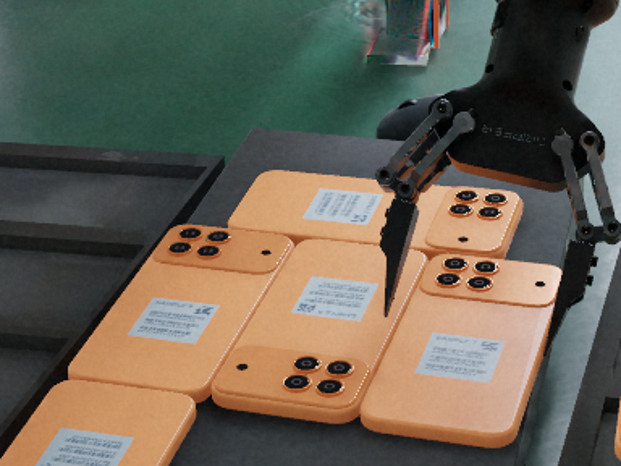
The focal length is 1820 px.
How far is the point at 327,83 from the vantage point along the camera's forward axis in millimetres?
1351

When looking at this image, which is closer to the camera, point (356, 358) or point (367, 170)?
point (356, 358)

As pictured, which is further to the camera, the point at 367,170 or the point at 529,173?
the point at 367,170

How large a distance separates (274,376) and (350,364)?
1.52 inches

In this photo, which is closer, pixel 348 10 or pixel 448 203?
pixel 448 203

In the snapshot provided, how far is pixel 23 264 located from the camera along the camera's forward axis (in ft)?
3.523

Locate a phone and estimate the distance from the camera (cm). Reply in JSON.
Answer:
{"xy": [314, 301], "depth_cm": 97.2}

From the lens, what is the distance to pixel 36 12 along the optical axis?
150.1cm

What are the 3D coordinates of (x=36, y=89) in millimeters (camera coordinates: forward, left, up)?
(1351, 204, 107)

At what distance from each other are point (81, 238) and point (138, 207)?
66 millimetres

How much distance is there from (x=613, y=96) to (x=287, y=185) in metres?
0.333

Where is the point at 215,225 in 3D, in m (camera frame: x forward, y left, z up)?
(1.069, 0.056, 0.004)

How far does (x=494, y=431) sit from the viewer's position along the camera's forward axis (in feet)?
2.832

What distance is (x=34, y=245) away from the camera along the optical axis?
1087 millimetres

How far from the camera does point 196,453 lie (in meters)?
0.872

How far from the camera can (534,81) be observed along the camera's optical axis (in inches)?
36.64

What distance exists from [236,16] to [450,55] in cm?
19.2

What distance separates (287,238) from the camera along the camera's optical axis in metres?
1.031
